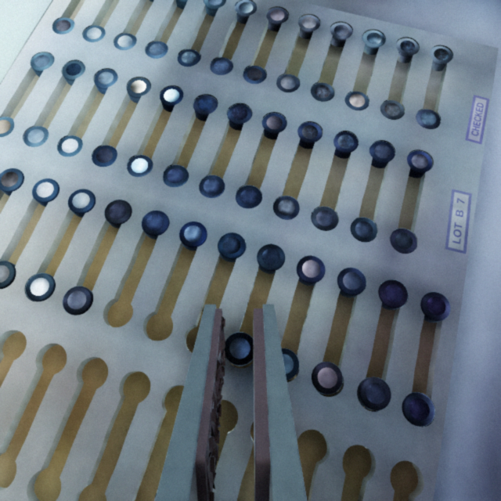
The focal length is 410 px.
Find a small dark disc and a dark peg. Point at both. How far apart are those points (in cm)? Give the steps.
Small dark disc: pixel (412, 411), depth ~ 13.7 cm
Dark peg: pixel (308, 265), depth ~ 15.3 cm
Gap in the image plane ~ 5.8 cm
Depth gap = 15.3 - 13.7 = 1.6 cm
Distance = sqrt(gap in the image plane**2 + depth gap**2) = sqrt(5.8**2 + 1.6**2) = 6.0 cm
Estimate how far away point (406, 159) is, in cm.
16.9
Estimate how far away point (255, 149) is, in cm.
17.0
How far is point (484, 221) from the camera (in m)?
0.168
